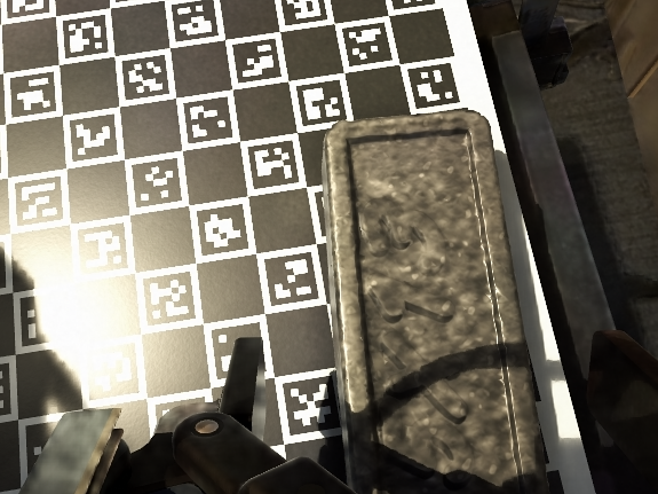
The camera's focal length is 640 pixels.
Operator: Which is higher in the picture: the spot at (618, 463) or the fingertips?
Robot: The fingertips are higher in the picture.
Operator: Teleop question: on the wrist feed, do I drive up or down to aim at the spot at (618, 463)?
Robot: In the picture, down.
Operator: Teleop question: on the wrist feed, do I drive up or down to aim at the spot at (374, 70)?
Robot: In the picture, up.
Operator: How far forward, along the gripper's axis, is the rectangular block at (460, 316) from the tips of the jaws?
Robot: The rectangular block at (460, 316): 1.0cm.
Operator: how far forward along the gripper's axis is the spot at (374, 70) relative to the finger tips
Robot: Approximately 7.9cm.
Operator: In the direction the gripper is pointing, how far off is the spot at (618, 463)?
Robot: Approximately 5.1cm.
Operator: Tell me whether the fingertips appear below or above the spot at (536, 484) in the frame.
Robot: The fingertips appear above the spot at (536, 484) in the frame.
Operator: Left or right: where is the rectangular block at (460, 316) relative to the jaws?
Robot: The rectangular block at (460, 316)? right.
